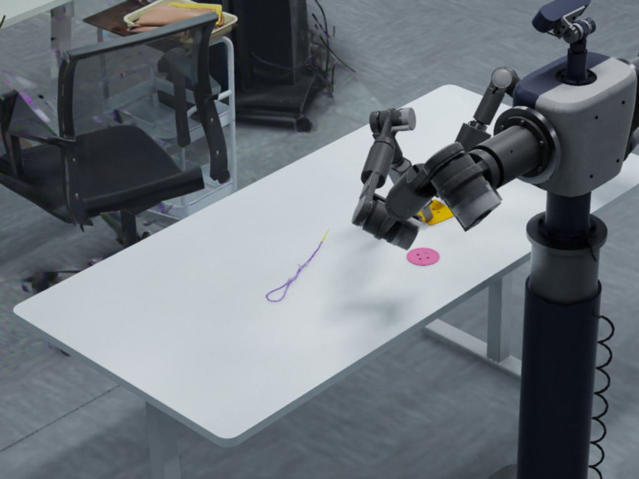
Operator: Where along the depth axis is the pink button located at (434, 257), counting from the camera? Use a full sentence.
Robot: The distance from the camera to the pink button located at (434, 257) comes out to 4.32 m.
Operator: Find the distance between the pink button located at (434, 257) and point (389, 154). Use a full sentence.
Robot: Point (389, 154) lies at a distance from the pink button located at (434, 257) of about 0.33 m.
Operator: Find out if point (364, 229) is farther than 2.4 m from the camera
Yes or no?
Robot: yes
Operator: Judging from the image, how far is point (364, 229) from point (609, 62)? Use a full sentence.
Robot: A straight line from point (364, 229) to point (609, 62) would be 0.66 m long.
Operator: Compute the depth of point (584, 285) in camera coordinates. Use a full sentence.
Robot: From where the picture was taken, point (584, 285) is about 4.07 m away.
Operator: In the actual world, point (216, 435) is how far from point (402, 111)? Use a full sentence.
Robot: In the real scene, point (216, 435) and point (402, 111) are separated by 0.96 m, point to point.
